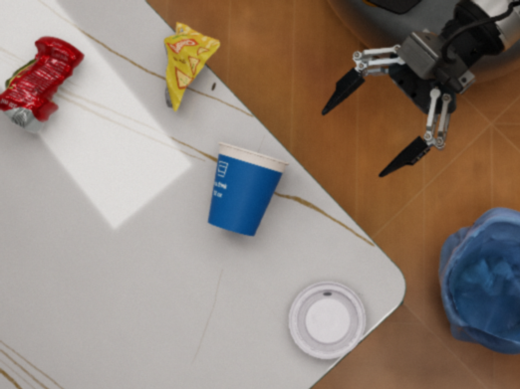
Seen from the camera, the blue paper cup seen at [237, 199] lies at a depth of 105 centimetres.
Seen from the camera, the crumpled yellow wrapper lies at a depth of 112 centimetres.
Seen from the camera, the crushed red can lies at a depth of 109 centimetres.
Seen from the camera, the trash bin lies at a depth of 182 centimetres.
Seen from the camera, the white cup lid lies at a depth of 108 centimetres.
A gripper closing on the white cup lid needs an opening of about 9 centimetres.
